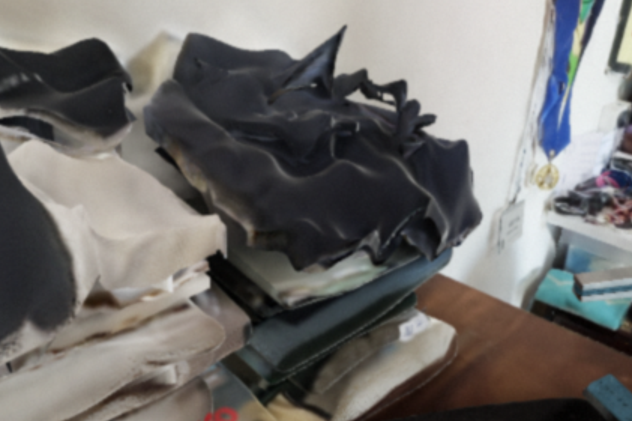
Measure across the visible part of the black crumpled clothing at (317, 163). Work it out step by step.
True size ~ 22.3 cm
Edge pixels: (186, 34), (399, 243)
Size in the image = sqrt((399 - 186)**2 + (243 - 34)**2) = 298 px
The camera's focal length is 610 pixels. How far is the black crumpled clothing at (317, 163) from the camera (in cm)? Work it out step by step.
Depth = focal length * true size / size in the image = 610 * 22.3 / 298 = 45.6 cm
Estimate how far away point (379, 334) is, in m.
0.537
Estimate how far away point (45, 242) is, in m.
0.257
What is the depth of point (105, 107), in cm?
33.9
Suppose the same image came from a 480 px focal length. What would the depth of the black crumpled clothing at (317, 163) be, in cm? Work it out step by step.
Depth = focal length * true size / size in the image = 480 * 22.3 / 298 = 35.9 cm
